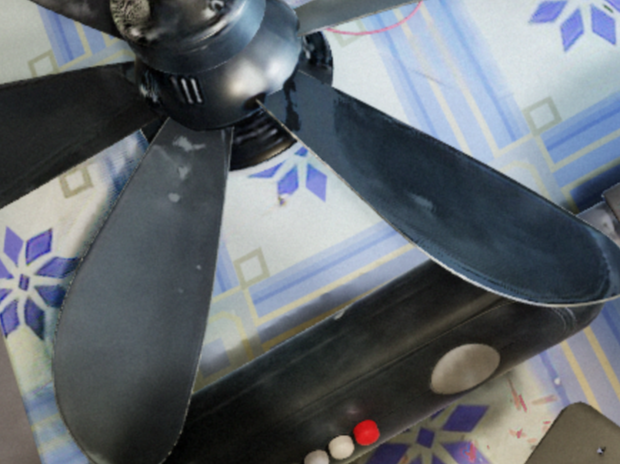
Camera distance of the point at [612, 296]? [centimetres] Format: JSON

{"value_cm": 70.1}

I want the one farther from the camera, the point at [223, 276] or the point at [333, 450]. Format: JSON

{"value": "point at [223, 276]"}

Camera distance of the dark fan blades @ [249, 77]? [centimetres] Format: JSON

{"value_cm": 81.8}

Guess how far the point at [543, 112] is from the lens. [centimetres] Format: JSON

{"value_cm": 86.0}

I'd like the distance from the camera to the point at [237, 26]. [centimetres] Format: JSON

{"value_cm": 77.3}

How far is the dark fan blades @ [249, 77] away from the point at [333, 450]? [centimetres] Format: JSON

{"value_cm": 25.0}

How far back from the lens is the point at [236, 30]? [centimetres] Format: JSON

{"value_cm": 77.4}

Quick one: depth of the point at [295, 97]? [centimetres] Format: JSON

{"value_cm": 82.1}

